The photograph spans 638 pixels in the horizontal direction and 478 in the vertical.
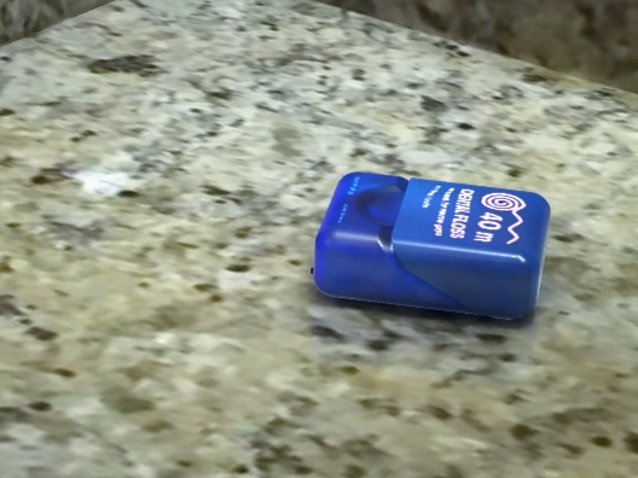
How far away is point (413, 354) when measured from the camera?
45.8 centimetres

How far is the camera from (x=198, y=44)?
61.7cm

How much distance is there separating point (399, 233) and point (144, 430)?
0.08m

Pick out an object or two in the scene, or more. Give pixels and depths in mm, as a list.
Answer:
- blue container (366,245): 469 mm

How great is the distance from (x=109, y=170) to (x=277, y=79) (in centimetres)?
7.8

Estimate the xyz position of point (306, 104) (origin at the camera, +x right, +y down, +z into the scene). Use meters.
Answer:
(-0.004, -0.038, 0.580)

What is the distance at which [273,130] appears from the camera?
563 millimetres

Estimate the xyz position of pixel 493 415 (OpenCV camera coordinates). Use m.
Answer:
(0.037, 0.037, 0.436)

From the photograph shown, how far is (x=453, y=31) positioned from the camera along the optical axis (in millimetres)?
627

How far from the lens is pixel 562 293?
48.6cm

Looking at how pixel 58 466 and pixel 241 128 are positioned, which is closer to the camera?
pixel 58 466

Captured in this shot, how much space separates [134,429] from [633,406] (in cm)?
10.7

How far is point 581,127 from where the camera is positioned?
573 millimetres

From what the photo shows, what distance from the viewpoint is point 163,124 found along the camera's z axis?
563 mm

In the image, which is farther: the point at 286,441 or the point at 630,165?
the point at 630,165

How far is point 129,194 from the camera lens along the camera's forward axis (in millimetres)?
524

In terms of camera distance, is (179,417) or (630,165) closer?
(179,417)

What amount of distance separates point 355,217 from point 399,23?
172 millimetres
